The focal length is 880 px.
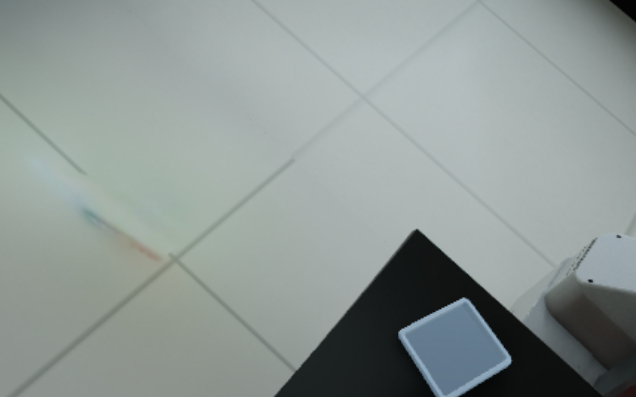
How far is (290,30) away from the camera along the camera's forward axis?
2401 millimetres

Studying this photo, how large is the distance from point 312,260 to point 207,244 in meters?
0.247

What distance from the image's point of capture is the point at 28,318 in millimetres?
1595

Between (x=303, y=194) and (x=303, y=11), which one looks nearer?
(x=303, y=194)

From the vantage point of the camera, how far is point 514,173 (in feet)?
8.106

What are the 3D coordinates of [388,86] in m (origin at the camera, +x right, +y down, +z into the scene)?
(0.196, -0.309, 2.446)

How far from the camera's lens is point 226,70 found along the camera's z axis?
2.198 m

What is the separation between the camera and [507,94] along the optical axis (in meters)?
2.681

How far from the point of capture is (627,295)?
1735mm

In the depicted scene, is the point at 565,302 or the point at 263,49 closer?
the point at 565,302

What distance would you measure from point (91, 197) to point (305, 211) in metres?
0.495

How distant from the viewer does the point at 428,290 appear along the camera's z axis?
1443 millimetres

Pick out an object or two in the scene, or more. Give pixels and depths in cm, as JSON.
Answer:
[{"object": "box lid", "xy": [455, 356], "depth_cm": 138.5}]

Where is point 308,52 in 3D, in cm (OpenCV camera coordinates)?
(-2.6, -39.3, 237.9)

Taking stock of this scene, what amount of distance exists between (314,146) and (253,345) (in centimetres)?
60.0

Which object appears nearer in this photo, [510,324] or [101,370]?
[510,324]

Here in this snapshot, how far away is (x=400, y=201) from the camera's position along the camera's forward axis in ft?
7.218

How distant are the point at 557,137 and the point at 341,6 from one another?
0.763 meters
